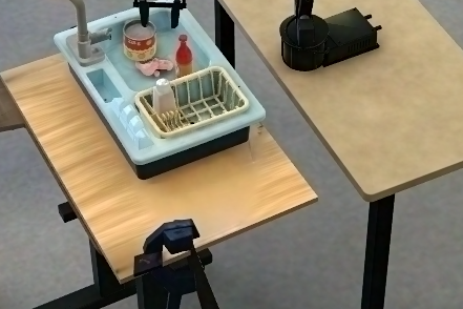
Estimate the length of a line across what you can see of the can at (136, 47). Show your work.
Real span ≈ 6.1 cm
Edge pixels: (124, 47), (155, 47)
Apparent span = 155 - 124 = 31 px
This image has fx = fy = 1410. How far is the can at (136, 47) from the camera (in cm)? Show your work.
Distance = focal length × real span / apparent span = 1410 × 6.1 / 31 = 277.5 cm
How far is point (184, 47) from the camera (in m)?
2.688
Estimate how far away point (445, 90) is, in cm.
282.8
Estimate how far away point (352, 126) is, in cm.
274.5
